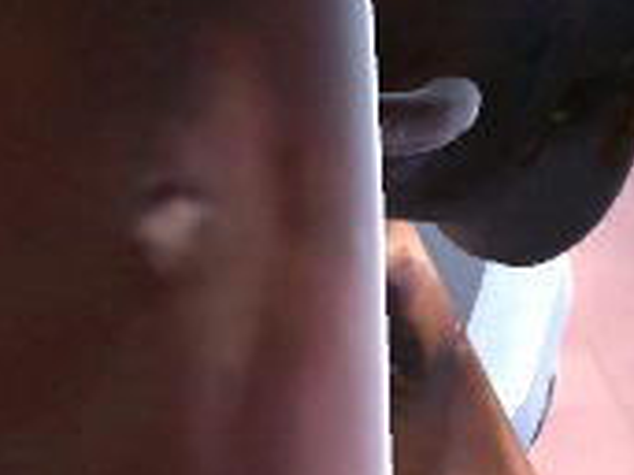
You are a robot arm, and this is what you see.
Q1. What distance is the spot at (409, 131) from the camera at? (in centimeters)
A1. approx. 33.4cm

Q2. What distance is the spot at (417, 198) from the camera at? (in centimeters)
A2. approx. 38.3cm

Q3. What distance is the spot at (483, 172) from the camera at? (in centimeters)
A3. approx. 37.7cm

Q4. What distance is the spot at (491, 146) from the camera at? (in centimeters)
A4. approx. 37.1cm

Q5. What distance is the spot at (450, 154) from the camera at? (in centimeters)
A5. approx. 36.9cm

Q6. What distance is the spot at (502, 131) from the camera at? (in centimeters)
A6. approx. 36.8cm

